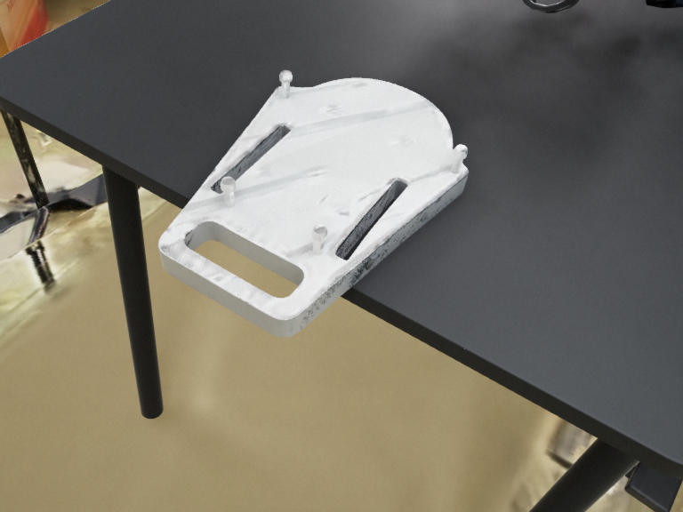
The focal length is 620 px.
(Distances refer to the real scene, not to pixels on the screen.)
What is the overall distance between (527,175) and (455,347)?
19.4 cm

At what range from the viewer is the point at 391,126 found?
529 millimetres

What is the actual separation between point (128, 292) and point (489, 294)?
0.60m

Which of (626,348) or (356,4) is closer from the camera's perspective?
(626,348)

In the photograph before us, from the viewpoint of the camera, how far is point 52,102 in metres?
0.55

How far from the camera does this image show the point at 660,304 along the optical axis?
1.491 feet

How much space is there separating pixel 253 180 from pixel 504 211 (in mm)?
204

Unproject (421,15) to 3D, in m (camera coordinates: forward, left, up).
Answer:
(0.697, -0.090, 0.272)

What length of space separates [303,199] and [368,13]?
327mm

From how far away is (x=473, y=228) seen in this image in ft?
1.60

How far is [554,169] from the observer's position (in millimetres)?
543

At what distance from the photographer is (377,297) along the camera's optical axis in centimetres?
43.8

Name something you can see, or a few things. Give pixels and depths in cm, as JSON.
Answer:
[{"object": "white slab", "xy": [301, 171], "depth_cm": 48.4}]

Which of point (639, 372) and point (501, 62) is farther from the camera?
point (501, 62)

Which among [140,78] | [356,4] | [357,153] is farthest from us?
[356,4]

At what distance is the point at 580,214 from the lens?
509 mm

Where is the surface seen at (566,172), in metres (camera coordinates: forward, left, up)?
(0.542, -0.198, 0.074)

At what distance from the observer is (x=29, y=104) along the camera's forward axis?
543 millimetres
